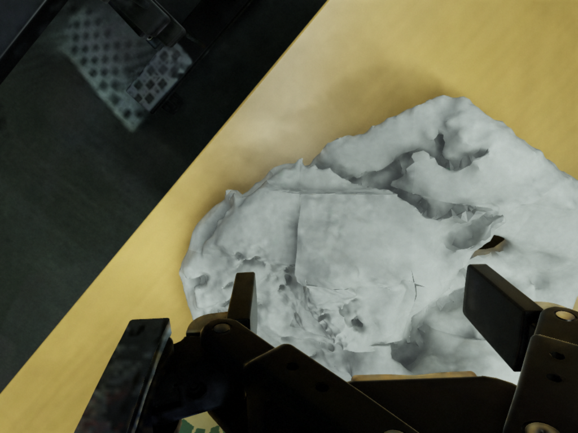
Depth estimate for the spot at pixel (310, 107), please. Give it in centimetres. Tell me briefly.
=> Depth: 23.6 cm.
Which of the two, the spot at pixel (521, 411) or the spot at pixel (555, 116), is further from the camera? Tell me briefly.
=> I think the spot at pixel (555, 116).
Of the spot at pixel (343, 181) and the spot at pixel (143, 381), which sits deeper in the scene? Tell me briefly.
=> The spot at pixel (343, 181) is further away.
